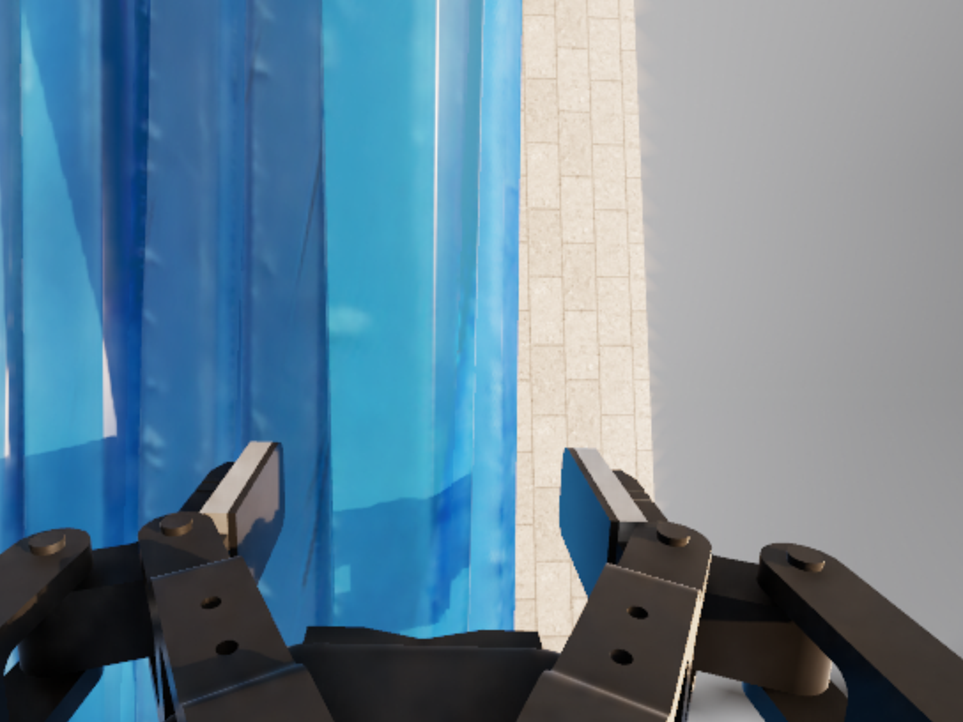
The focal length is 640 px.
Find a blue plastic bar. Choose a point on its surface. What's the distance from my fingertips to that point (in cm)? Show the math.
Where the fingertips would meet: at (422, 484), depth ≈ 15.1 cm
Blue plastic bar: at (418, 437), depth ≈ 13.4 cm
Ahead = object depth − fingertip depth = 13.4 − 15.1 = -1.7 cm
Right of the fingertips ≈ -0.1 cm
Down from the fingertips ≈ -1.4 cm
Total distance = √(ahead² + right² + down²) = √((-1.7)² + (-0.1)² + (-1.4)²) = 2.2 cm
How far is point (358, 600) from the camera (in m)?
0.142
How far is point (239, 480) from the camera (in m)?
0.127
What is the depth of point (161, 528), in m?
0.104
